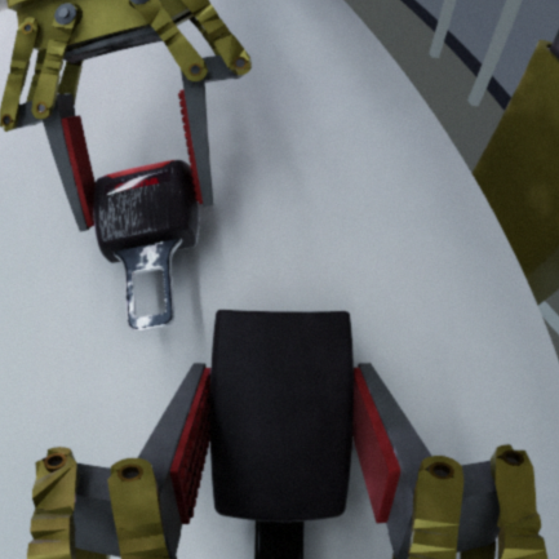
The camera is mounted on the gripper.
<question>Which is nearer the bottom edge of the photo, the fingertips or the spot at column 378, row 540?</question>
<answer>The spot at column 378, row 540 is closer to the bottom edge than the fingertips.</answer>
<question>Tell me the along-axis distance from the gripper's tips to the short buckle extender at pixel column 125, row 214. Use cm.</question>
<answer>Estimated 4.5 cm.</answer>
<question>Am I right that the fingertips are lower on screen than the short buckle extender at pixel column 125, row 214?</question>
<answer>Yes.</answer>
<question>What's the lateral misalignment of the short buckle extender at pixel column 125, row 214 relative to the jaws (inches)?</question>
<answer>Close to 2.8 in left.</answer>
